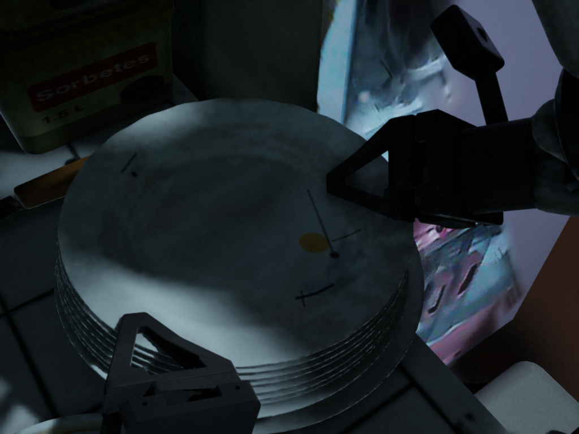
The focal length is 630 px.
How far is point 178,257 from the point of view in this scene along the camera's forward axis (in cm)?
41.8

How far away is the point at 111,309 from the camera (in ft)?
1.22

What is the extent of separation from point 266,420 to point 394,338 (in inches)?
4.20

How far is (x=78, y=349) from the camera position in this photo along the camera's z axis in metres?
0.39

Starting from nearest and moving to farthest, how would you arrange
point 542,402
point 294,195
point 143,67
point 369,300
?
1. point 369,300
2. point 294,195
3. point 143,67
4. point 542,402

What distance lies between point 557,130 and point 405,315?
208 millimetres

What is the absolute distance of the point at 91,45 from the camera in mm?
525

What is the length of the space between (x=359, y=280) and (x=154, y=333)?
0.430ft

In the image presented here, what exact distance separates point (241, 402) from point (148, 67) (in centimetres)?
38.6

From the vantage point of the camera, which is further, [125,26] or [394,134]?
[125,26]

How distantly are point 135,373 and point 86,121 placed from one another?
34.8cm

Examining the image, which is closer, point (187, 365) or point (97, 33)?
point (187, 365)

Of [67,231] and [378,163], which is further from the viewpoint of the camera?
[378,163]

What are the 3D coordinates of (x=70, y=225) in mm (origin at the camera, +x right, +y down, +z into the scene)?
(-143, 6, 411)

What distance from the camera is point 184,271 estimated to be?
410 millimetres

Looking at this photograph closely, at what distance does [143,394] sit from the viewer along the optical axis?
1.000 feet

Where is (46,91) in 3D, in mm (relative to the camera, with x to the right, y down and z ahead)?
(-208, -107, 539)

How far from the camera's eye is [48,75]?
0.53 meters

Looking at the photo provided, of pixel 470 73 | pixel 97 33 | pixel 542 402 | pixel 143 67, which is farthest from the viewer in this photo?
pixel 542 402

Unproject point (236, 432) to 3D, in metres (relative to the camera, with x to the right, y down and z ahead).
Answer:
(-0.026, 0.104, 0.305)

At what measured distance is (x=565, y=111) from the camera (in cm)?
26.9

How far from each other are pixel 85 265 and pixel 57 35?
0.726 feet

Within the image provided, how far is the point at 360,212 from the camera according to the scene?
446mm
